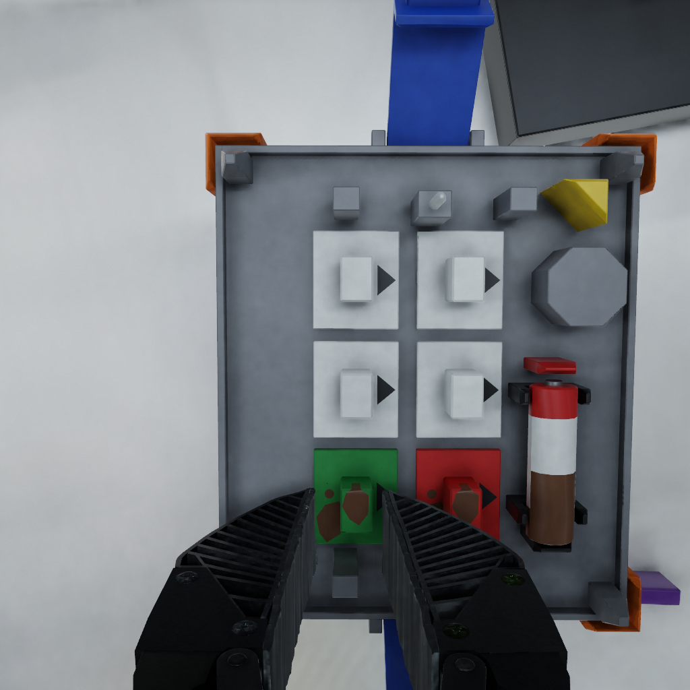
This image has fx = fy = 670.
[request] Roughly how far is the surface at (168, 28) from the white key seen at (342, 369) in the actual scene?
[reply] 231 mm or so.
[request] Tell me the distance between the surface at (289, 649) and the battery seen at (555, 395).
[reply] That's roughly 105 mm.
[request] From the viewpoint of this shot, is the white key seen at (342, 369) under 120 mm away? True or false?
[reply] false
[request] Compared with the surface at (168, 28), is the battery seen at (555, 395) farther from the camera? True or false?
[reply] false
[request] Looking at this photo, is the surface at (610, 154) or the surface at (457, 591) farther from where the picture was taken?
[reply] The farther one is the surface at (610, 154).
